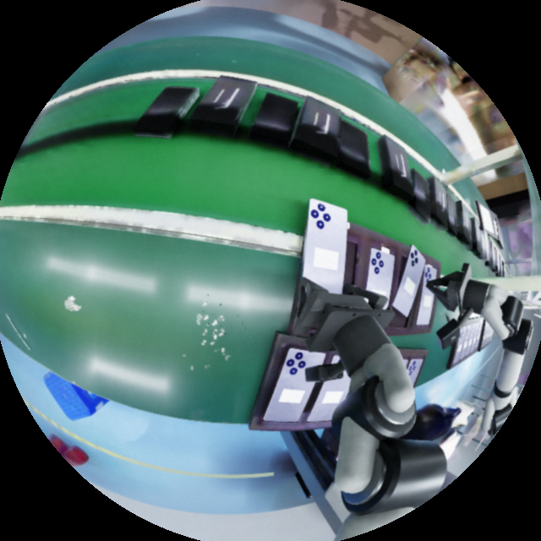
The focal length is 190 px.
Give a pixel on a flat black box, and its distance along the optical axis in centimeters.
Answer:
(275,118), 31.2 centimeters

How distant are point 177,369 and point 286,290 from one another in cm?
23.6

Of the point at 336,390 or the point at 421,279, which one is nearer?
the point at 336,390

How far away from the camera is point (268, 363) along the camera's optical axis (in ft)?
0.981

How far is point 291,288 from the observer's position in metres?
0.325

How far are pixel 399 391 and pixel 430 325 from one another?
0.495m

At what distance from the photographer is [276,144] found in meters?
0.326

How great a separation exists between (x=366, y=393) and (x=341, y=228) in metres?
0.254

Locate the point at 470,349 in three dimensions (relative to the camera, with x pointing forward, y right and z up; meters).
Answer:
(0.534, 1.018, -0.402)

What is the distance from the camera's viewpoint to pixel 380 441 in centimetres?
7.8

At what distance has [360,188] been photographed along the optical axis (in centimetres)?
38.0

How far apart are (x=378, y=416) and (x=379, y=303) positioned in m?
0.164

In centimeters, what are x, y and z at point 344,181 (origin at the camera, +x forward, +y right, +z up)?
(36.9, 16.2, 19.5)

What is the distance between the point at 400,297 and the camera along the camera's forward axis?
14.01 inches

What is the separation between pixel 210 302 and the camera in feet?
0.957

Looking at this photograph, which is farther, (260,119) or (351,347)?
(260,119)

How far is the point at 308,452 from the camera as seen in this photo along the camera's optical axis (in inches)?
17.46

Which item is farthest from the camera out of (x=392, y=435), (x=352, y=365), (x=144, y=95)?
(x=144, y=95)
